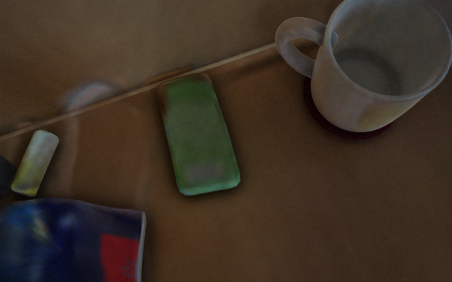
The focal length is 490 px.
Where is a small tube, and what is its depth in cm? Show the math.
Position in the image: (33, 161)
Opposite edges: (21, 194), (48, 132)
Size in pixels = sqrt((48 - 21)**2 + (194 - 132)**2) = 68 px
Actual size ~ 5.0 cm
Distance from the camera = focal length * actual size / size in pixels = 490 * 5.0 / 68 = 36.0 cm
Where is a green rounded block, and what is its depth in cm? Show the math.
Position in the image: (214, 157)
Opposite edges: (182, 76), (211, 191)
Size in pixels = sqrt((211 - 182)**2 + (191 - 76)**2) = 119 px
Actual size ~ 9.8 cm
Distance from the camera = focal length * actual size / size in pixels = 490 * 9.8 / 119 = 40.4 cm
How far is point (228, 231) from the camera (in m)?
0.370
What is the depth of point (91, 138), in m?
0.388
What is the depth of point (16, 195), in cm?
37.0
